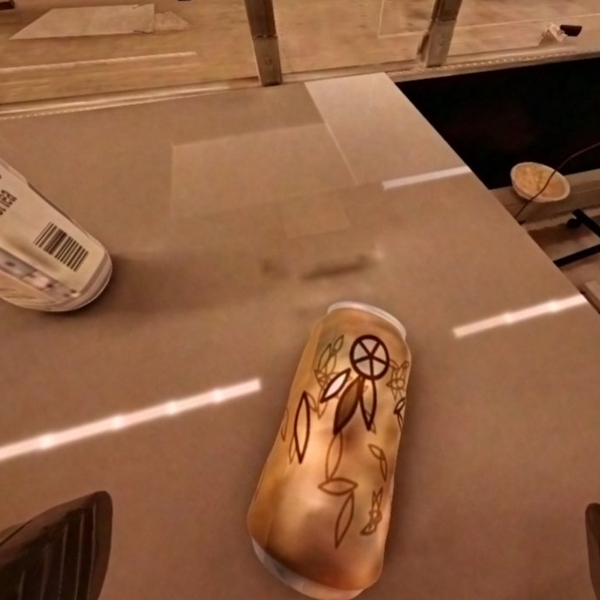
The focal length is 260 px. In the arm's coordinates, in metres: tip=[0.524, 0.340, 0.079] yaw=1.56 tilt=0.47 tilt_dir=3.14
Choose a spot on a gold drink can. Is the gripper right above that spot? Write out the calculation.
Gold drink can: pixel (320, 457)
Spot straight below the gripper: (341, 489)
Offset right in the picture ≈ -0.008 m
Offset up in the picture ≈ 0.010 m
Picture right, in the arm's axes = (cos(yaw), sin(yaw)) = (cos(1.56), sin(1.56)) = (0.011, 1.000)
Picture up, in the arm's axes = (-sin(yaw), cos(yaw)) = (-1.000, 0.011)
Move = offset right × picture right + offset up × picture up = -0.008 × (0.011, 1.000) + 0.010 × (-1.000, 0.011) = (-0.010, -0.008) m
New position = tip + move = (0.524, 0.340) + (-0.010, -0.008) = (0.514, 0.332) m
Distance to move = √((-0.010)² + (-0.008)²) = 0.013 m
Lined up (within 0.02 m)? 0.013 < 0.02, so yes
